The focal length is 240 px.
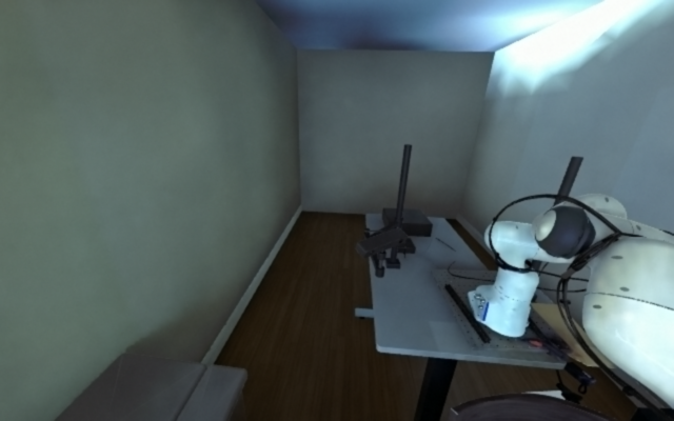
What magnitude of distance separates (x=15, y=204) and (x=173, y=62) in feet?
2.834

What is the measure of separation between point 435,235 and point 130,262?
1.616m

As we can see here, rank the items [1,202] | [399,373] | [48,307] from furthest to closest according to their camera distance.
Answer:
[399,373]
[48,307]
[1,202]

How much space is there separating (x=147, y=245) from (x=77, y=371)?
46.1 cm

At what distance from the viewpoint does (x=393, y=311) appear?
0.965 metres

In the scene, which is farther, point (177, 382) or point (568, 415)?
point (177, 382)

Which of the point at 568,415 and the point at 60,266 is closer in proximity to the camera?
the point at 568,415

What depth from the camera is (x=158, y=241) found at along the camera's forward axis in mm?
1123

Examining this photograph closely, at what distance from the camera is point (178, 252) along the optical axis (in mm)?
1259

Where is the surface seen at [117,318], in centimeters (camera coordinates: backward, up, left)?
(-94.1, -42.0, 85.5)

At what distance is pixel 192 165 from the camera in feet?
4.359

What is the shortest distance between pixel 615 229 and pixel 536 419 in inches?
24.81

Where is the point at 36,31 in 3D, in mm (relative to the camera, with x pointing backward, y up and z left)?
(-661, 491, 821)

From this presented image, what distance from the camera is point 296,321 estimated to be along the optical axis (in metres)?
1.985

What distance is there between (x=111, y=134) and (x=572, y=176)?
1686 mm

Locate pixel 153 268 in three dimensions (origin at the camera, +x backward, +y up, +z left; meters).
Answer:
(-1.101, -0.266, 0.837)

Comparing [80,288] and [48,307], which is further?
[80,288]

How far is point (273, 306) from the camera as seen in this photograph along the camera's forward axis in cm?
212.9

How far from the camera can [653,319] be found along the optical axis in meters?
0.313

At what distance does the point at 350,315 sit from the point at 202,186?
1.515m

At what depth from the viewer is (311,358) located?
1689mm

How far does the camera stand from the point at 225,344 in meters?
1.769

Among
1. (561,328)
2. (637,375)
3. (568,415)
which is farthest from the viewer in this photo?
(561,328)
